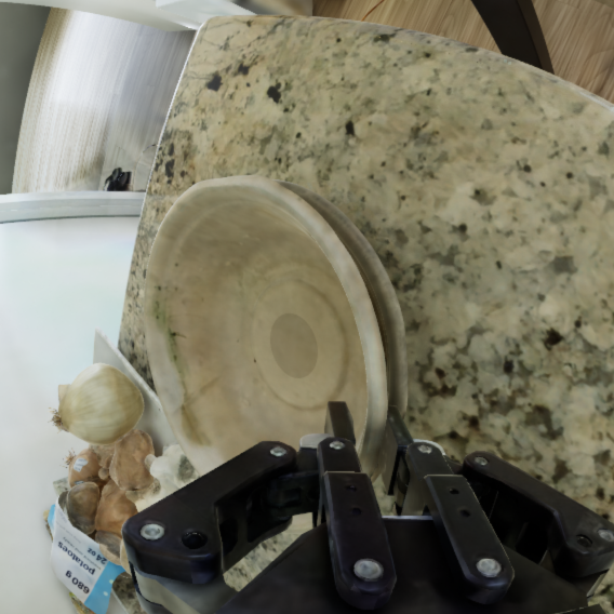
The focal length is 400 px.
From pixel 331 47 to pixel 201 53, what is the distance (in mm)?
153

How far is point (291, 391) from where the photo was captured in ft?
0.863

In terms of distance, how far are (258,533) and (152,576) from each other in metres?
0.042

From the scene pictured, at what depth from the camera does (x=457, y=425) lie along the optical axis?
207 mm

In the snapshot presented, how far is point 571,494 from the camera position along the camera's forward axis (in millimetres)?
163

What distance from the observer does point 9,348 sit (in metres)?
0.716

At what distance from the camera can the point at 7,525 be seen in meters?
0.399

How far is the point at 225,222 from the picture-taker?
9.18 inches

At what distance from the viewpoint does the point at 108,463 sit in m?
0.421

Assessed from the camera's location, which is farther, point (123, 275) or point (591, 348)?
point (123, 275)

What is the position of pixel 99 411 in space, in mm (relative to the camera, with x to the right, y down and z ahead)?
(-209, 97, 354)

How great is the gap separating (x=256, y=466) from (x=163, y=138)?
0.366 meters

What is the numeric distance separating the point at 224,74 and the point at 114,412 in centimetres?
33.8

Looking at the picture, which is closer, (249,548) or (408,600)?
(408,600)

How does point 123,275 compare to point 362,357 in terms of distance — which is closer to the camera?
point 362,357

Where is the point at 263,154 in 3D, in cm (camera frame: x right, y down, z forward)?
(-3.1, -11.6, 28.5)

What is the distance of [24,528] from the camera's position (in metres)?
0.411
